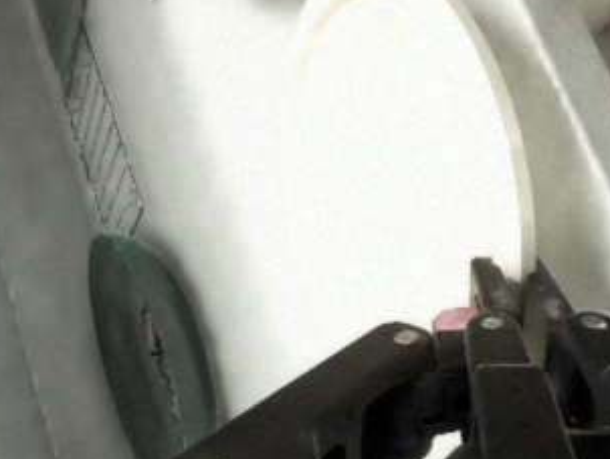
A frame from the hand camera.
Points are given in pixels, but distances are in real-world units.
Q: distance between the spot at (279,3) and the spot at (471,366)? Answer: 239 mm.
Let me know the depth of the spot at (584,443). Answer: 86 mm.
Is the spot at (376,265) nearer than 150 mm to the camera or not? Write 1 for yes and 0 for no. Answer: 0
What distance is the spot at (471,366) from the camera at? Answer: 106 mm.
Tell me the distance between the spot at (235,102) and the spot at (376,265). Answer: 156 mm.
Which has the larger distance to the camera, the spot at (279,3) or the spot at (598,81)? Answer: The spot at (279,3).
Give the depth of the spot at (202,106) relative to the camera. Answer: 406 mm.
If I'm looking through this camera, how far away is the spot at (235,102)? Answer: 363 mm.
